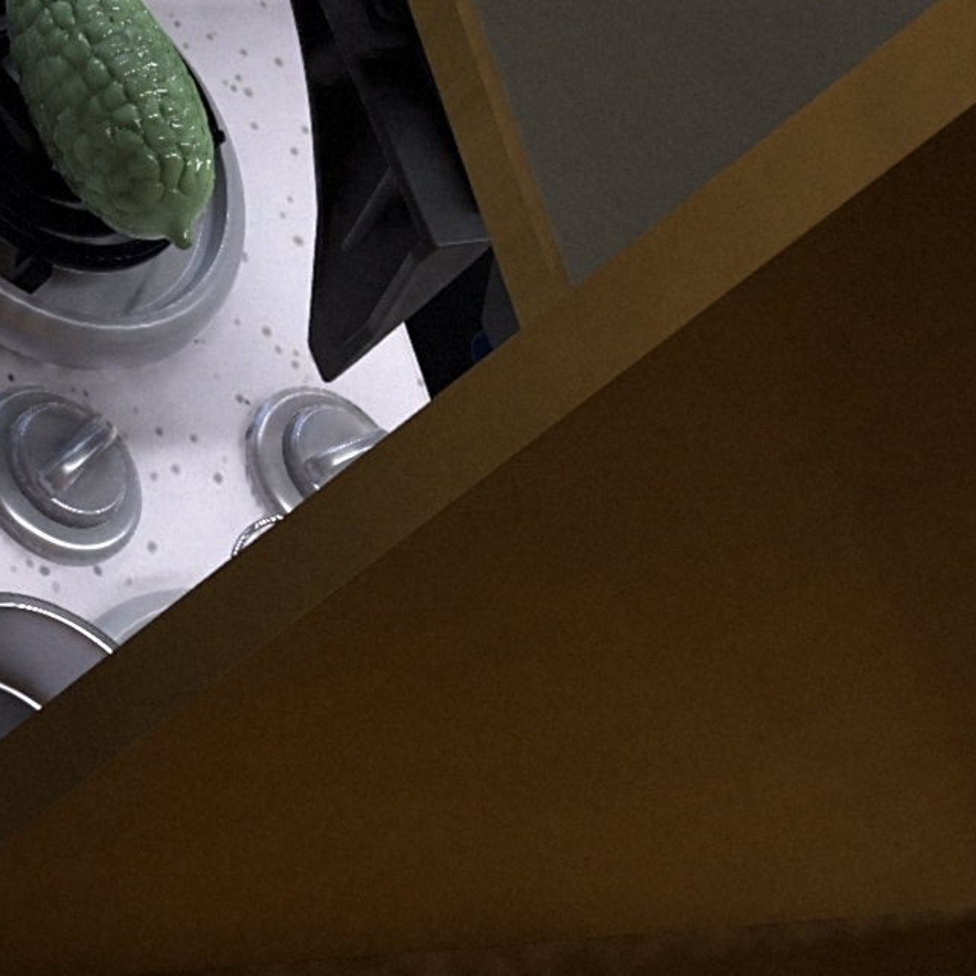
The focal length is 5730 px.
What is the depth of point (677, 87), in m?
1.04
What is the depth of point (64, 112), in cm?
150.2
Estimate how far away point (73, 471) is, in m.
1.48
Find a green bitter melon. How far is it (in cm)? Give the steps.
Location: (125, 138)
Edges: (42, 144), (196, 88)
Size in pixels = √((196 − 42)² + (144 − 88)²) = 164 px
Actual size ≈ 4.3 cm
Distance from the camera = focal length × actual size ÷ size in pixels = 5730 × 4.3 ÷ 164 = 150.2 cm
